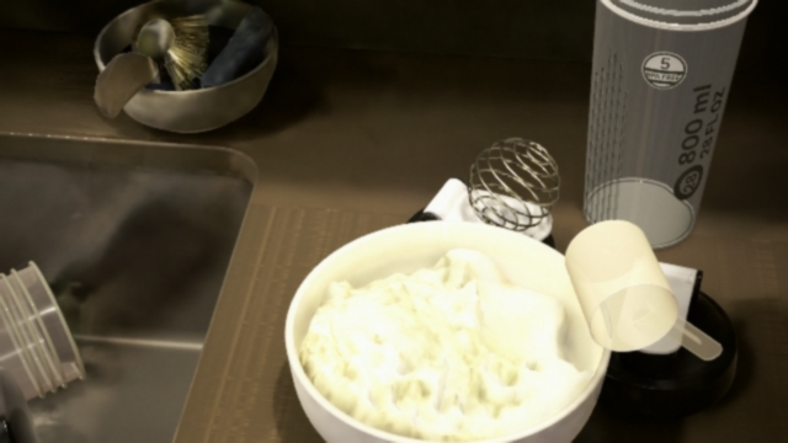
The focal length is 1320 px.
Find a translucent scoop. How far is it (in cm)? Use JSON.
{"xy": [592, 267], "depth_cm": 64.7}
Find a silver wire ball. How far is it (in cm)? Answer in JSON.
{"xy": [520, 143], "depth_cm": 75.9}
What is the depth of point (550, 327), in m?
0.707
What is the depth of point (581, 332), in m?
0.702
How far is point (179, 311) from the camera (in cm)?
100.1
